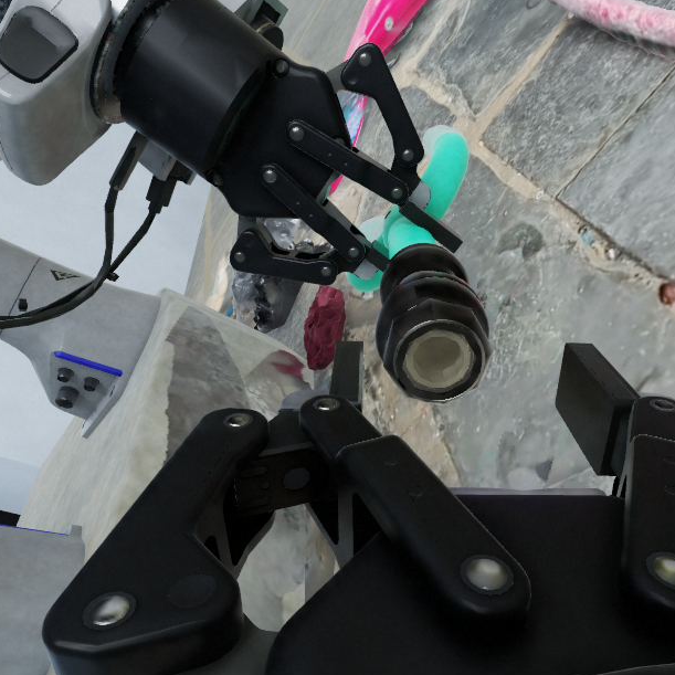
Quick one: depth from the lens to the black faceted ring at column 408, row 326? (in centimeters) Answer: 16.6
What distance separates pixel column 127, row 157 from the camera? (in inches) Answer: 12.1
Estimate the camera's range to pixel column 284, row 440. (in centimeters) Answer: 11.9
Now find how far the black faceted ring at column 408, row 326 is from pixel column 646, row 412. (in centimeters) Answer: 7.2
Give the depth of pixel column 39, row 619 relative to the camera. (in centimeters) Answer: 43.2
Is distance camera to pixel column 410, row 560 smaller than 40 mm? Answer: No.
